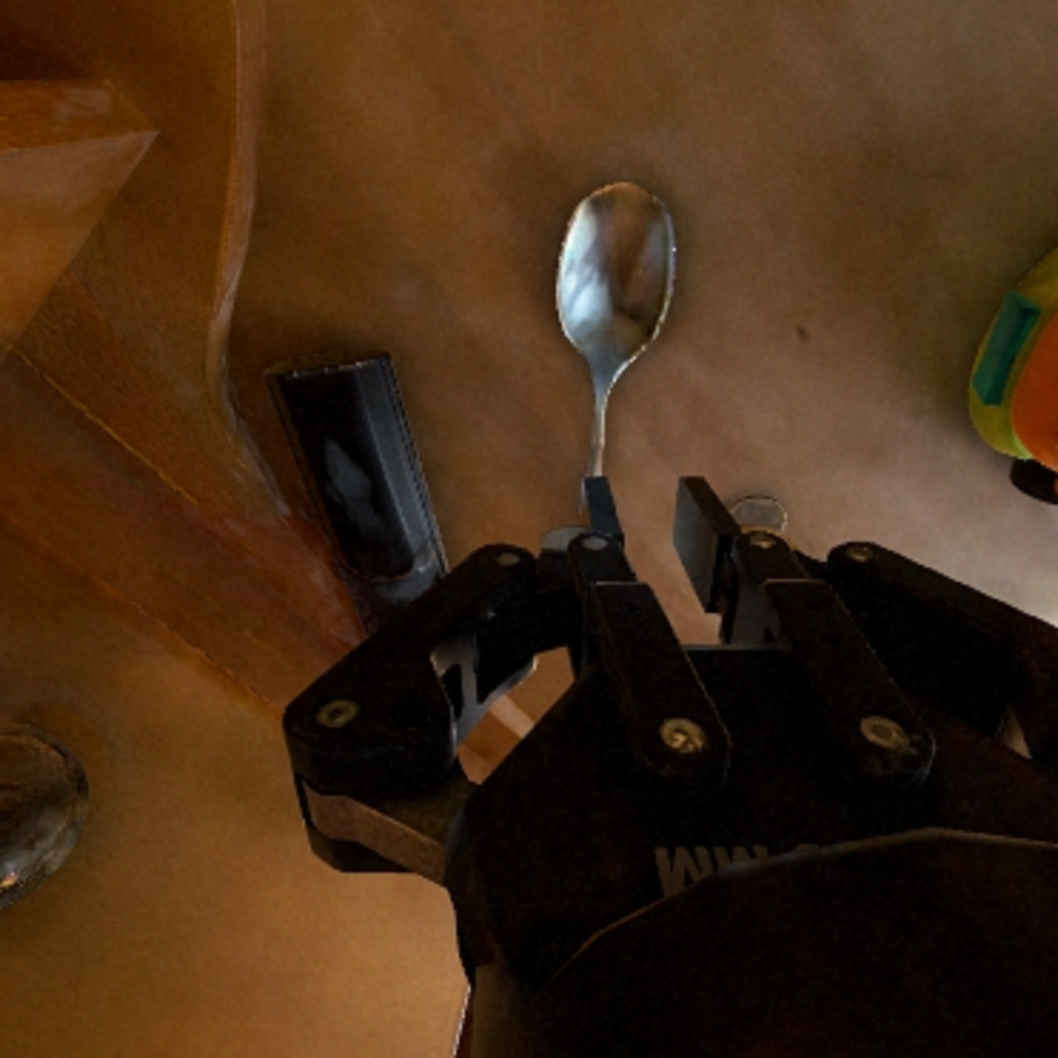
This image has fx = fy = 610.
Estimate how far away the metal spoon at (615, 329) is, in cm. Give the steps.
True size ≈ 3.3 cm
Edge pixels: (562, 323), (655, 335)
Size in pixels = sqrt((655 - 562)^2 + (335 - 323)^2) = 94 px
Distance from the camera = focal length * true size / size in pixels = 610 * 3.3 / 94 = 21.4 cm
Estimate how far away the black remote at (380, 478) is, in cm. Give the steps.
True size ≈ 5.2 cm
Edge pixels: (311, 505), (418, 464)
Size in pixels = sqrt((418 - 311)^2 + (505 - 464)^2) = 115 px
Distance from the camera = focal length * true size / size in pixels = 610 * 5.2 / 115 = 27.6 cm
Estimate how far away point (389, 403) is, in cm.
24.2
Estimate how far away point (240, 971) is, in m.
0.10
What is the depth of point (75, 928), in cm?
8.8
